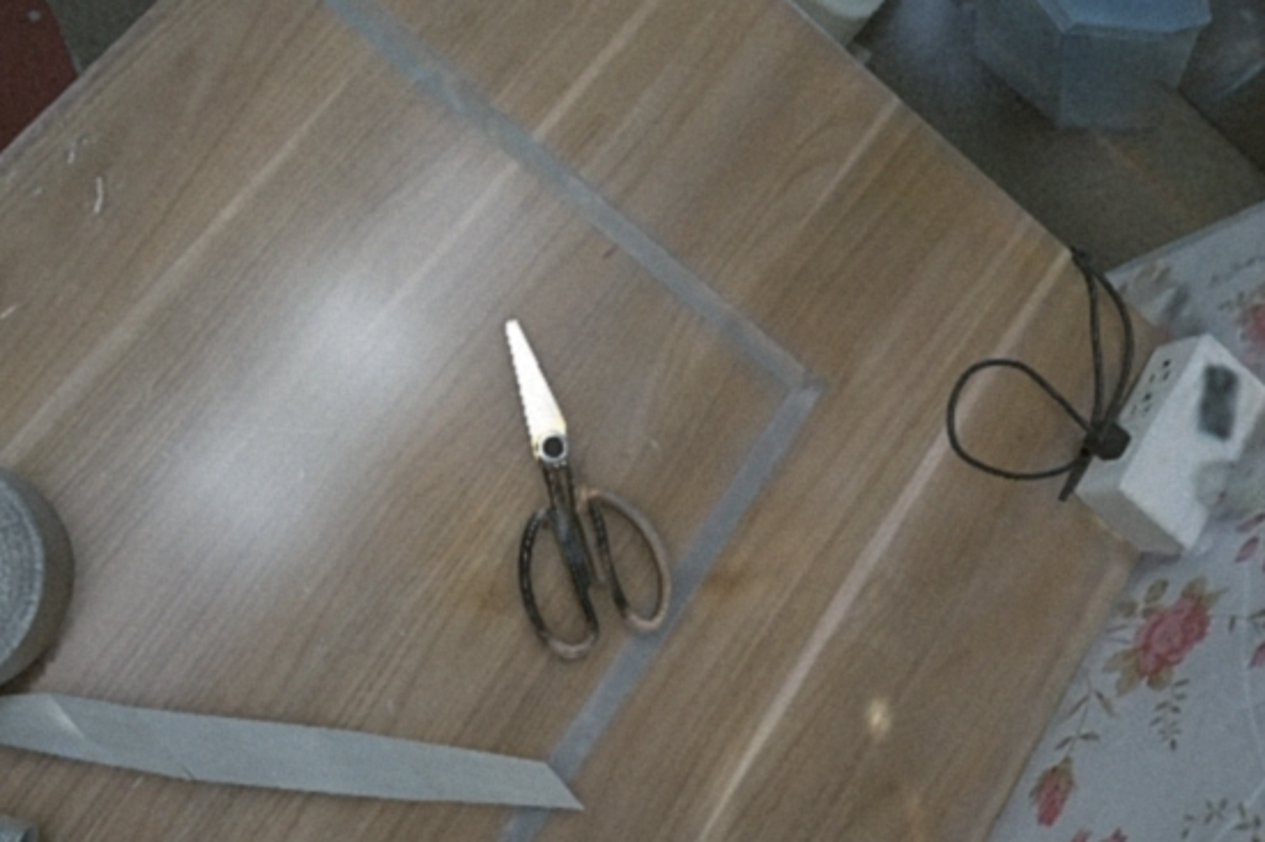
Question: Longest visible extent of the white power socket box?
Answer: approximately 5.8 in

Question: i need the depth for the white power socket box
Answer: approximately 25.3 in

